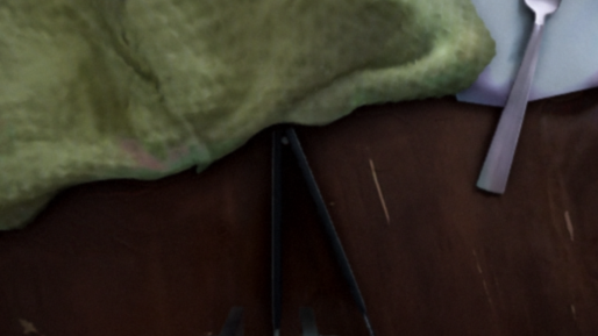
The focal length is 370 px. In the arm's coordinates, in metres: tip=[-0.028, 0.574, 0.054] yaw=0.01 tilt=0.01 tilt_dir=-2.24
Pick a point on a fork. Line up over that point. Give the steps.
Fork: at (504, 140)
Spot straight below the gripper: (276, 294)
Error right in the picture ~ 0.154 m
Error up in the picture ~ 0.098 m
Picture right, in the arm's axes = (cos(yaw), sin(yaw)) = (cos(0.01), sin(0.01)) = (1.000, 0.010)
Picture up, in the arm's axes = (-sin(yaw), cos(yaw)) = (-0.010, 1.000)
Move = error right * picture right + error up * picture up = 0.154 * (1.000, 0.010) + 0.098 * (-0.010, 1.000) = (0.153, 0.100) m
New position = tip + move = (-0.028, 0.574) + (0.153, 0.100) = (0.125, 0.674) m
Length of the move = sqrt(0.153**2 + 0.100**2) = 0.183 m
Already lined up (within 0.02 m)? 0.183 >= 0.02, so no
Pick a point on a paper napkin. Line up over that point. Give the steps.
Paper napkin: at (572, 50)
Spot straight below the gripper: (276, 294)
Error right in the picture ~ 0.201 m
Error up in the picture ~ 0.160 m
Picture right, in the arm's axes = (cos(yaw), sin(yaw)) = (cos(0.01), sin(0.01)) = (1.000, 0.010)
Picture up, in the arm's axes = (-sin(yaw), cos(yaw)) = (-0.010, 1.000)
Move = error right * picture right + error up * picture up = 0.201 * (1.000, 0.010) + 0.160 * (-0.010, 1.000) = (0.199, 0.162) m
New position = tip + move = (-0.028, 0.574) + (0.199, 0.162) = (0.171, 0.736) m
Length of the move = sqrt(0.199**2 + 0.162**2) = 0.257 m
Already lined up (within 0.02 m)? 0.257 >= 0.02, so no
